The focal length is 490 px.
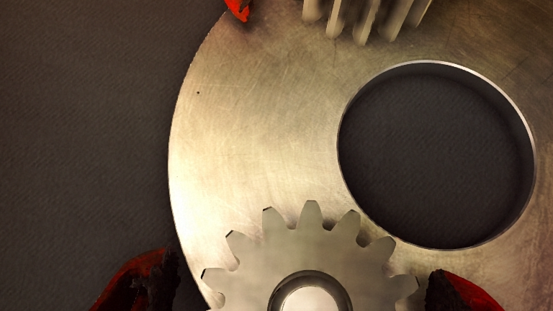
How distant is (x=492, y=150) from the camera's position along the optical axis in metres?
0.14

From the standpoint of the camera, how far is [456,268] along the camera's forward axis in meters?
0.12

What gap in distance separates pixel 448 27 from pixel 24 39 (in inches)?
4.77

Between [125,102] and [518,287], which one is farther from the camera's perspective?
[125,102]

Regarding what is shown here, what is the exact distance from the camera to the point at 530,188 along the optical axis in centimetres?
12.4

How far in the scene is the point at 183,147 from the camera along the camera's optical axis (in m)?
0.12

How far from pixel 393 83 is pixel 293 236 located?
67 millimetres

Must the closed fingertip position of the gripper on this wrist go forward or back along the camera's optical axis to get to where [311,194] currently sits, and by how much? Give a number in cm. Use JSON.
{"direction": "forward", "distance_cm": 2.0}

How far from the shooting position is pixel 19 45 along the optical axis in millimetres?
141

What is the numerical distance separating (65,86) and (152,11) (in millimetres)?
33

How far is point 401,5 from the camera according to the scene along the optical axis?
0.12 m

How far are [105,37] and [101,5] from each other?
11 millimetres

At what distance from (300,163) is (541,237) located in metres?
0.06

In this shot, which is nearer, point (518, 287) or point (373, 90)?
point (518, 287)

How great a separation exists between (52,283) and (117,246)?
1.8cm

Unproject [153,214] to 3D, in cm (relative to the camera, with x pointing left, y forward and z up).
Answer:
(3.2, 12.7, -1.5)

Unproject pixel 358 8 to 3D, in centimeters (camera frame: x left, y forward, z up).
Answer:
(-2.1, 12.7, 3.8)

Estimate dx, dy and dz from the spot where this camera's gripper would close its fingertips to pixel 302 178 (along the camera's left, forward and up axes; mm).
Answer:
(-1, 21, 22)

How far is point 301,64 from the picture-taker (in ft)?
0.43

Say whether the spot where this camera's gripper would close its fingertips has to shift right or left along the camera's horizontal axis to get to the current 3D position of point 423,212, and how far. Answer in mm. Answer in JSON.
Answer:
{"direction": "right", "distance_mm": 33}

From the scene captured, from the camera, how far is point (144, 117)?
13.5 cm

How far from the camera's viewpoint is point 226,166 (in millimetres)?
123

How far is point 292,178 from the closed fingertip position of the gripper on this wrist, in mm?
30

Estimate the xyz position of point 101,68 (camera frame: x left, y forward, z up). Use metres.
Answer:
(0.050, 0.140, 0.025)
